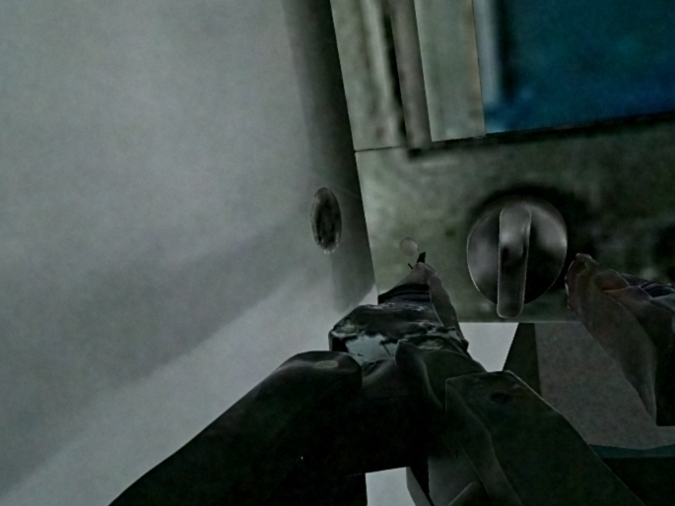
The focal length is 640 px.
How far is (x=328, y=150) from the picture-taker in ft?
0.783

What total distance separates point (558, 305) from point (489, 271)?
0.030 meters

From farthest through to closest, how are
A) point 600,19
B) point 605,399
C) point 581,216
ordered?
point 605,399 > point 581,216 > point 600,19

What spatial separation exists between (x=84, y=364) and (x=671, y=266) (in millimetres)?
172

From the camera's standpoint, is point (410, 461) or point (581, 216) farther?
point (581, 216)

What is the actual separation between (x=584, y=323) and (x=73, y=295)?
0.129 m

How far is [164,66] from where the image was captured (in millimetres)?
158

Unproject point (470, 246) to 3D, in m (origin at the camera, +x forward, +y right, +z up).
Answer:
(0.208, 0.043, 0.002)

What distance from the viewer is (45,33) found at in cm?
12.7

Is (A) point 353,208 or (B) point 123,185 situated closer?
(B) point 123,185

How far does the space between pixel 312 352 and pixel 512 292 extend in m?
0.102

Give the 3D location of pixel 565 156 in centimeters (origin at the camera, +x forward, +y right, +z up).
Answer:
(20.0, 7.2, 3.1)

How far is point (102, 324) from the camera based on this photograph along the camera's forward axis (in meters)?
0.138

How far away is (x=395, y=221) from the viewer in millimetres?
228

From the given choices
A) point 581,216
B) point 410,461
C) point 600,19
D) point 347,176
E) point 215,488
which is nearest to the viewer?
point 215,488

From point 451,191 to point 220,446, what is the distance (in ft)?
0.496

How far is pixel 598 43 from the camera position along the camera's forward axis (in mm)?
185

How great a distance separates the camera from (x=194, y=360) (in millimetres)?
165

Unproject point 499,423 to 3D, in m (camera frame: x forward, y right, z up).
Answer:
(0.074, 0.019, -0.020)

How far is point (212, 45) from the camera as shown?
6.90 inches

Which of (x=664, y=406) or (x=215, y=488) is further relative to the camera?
(x=664, y=406)

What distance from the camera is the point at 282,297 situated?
0.206 m

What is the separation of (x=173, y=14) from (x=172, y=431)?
4.07 inches
